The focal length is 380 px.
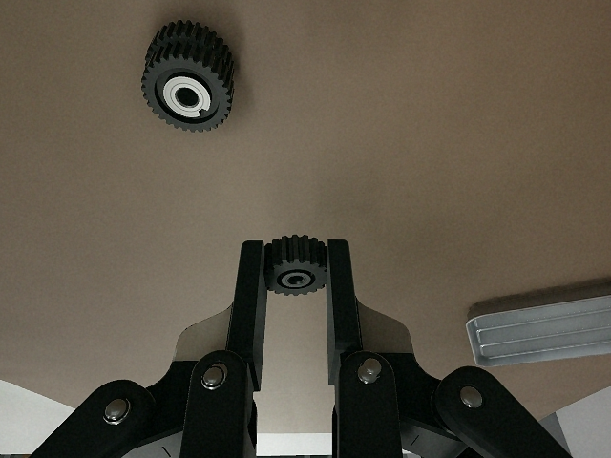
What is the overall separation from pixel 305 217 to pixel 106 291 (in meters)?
0.182

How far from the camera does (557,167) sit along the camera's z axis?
0.200 m

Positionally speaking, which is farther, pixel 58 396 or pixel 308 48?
pixel 58 396

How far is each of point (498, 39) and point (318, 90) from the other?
7.2cm

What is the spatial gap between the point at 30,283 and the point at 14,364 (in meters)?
0.219

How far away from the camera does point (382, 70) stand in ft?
0.513

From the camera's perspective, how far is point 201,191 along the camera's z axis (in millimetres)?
212

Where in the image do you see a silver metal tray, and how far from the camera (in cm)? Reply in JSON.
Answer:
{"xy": [490, 336], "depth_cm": 37.1}

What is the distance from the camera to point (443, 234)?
24.5 centimetres

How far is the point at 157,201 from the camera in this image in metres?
0.218

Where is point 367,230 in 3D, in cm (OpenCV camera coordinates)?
(3.9, 0.1, 24.1)

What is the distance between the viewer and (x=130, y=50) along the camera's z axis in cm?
14.9

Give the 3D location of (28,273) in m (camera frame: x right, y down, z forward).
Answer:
(-0.203, 0.032, 0.277)

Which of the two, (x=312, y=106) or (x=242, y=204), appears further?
(x=242, y=204)

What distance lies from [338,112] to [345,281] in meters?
0.097

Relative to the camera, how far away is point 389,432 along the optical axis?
0.236 feet

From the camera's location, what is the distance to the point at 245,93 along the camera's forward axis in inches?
6.47

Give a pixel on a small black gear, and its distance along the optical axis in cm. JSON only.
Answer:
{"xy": [288, 255], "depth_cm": 11.2}
